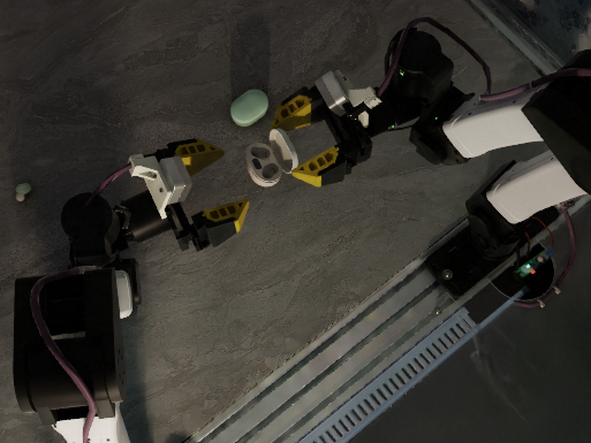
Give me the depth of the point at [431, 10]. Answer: The camera is 130.3 centimetres from the point at [431, 10].
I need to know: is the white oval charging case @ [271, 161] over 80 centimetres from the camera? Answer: Yep.
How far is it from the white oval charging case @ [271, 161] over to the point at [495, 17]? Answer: Somewhere around 54.1 centimetres.
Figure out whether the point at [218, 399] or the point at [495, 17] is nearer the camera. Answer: The point at [218, 399], by the look of it.
